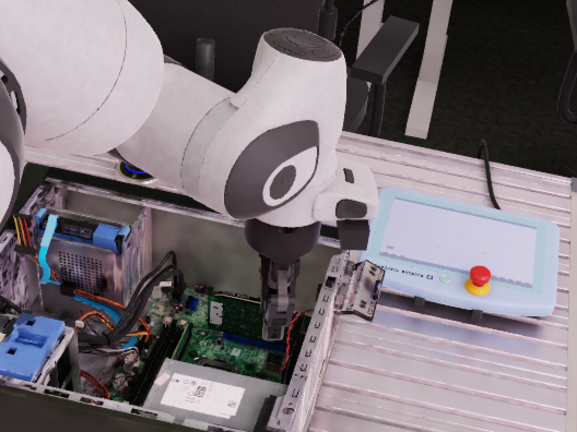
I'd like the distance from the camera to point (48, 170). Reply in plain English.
Relative to the camera, point (48, 170) sits at a depth of 1.31 m.
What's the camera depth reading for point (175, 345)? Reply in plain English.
The depth of point (175, 345) is 1.28 m.
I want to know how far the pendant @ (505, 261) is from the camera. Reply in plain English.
Relative to the camera, the pendant @ (505, 261) sits at a depth of 1.43 m.
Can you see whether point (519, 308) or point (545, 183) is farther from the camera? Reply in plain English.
Of the two, point (519, 308) and point (545, 183), the farther is point (545, 183).
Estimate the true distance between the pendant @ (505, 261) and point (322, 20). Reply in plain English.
Point (322, 20) lies at a distance from the pendant @ (505, 261) of about 0.44 m.
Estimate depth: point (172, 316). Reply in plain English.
Point (172, 316) lies at roughly 1.33 m from the camera.
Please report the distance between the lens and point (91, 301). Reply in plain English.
The distance from the camera to point (91, 301) is 1.30 m.
